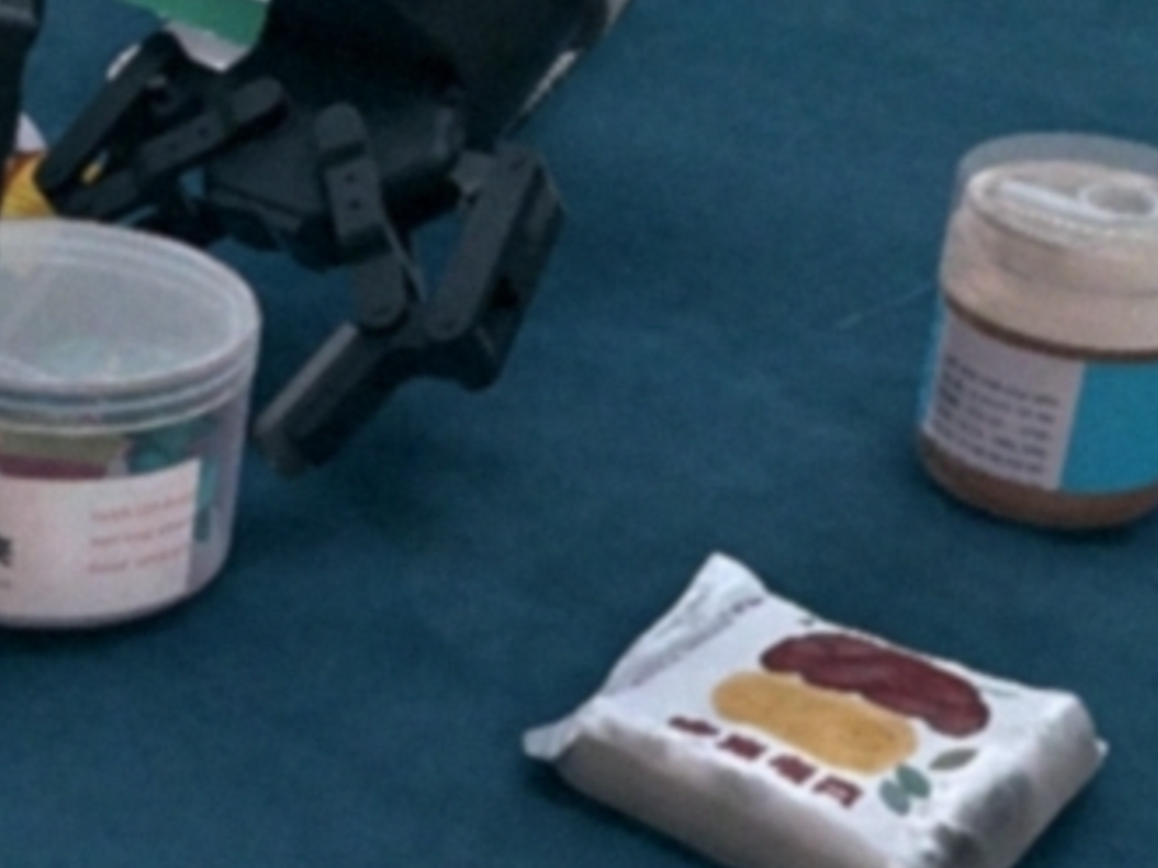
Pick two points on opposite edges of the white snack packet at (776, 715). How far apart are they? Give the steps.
Physical span: about 10.1 cm
Endpoints: (637, 642), (1028, 849)
Span in the image = sqrt((1028 - 637)^2 + (849 - 642)^2) = 442 px
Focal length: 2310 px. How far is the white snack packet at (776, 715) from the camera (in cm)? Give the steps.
Distance = focal length * physical span / span in the image = 2310 * 10.1 / 442 = 52.8 cm
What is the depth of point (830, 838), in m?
0.459
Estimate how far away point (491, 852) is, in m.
0.486
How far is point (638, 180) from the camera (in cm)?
82.5
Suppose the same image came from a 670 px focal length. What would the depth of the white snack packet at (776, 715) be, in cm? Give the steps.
Distance = focal length * physical span / span in the image = 670 * 10.1 / 442 = 15.3 cm
